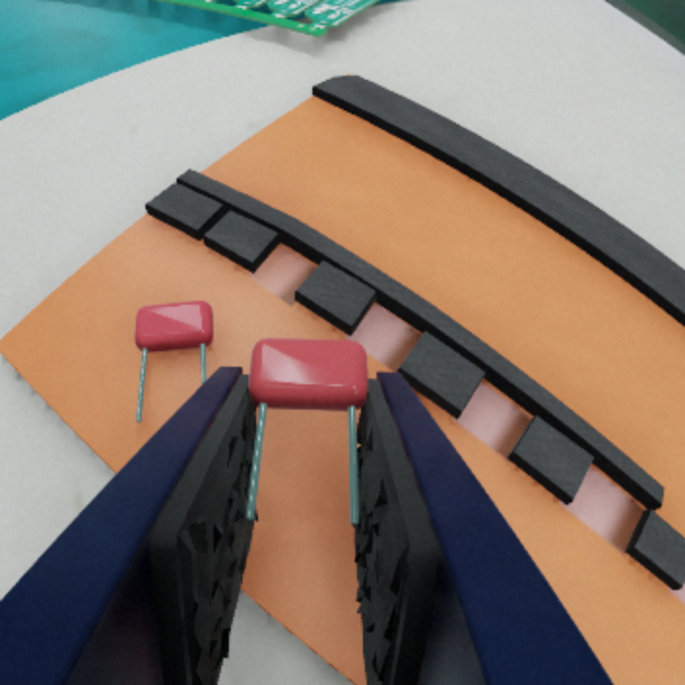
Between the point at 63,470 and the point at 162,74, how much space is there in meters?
0.139

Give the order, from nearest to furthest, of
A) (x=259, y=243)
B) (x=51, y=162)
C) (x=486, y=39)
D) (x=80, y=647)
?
(x=80, y=647), (x=259, y=243), (x=51, y=162), (x=486, y=39)

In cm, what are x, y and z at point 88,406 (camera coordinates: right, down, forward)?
(-5.1, 1.2, 10.7)

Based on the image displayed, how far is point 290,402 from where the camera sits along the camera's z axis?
7.6 centimetres

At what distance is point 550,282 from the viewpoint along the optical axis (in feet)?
0.431

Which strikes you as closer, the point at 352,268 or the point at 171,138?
the point at 352,268

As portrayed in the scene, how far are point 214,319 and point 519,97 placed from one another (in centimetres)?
13.3

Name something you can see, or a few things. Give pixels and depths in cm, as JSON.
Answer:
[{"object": "red capacitor", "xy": [274, 387], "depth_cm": 7.6}]

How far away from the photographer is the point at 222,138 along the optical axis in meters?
0.157

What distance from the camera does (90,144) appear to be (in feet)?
0.511

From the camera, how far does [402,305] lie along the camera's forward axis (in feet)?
0.388

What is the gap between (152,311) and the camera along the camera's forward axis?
0.372 feet

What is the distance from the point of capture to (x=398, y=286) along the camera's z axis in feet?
0.395

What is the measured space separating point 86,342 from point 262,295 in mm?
40

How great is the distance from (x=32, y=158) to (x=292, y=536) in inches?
5.46

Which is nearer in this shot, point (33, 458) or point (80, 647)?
point (80, 647)

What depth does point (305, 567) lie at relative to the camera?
0.094 metres

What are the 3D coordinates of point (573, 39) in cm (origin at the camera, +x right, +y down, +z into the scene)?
(10.0, -13.2, 21.1)
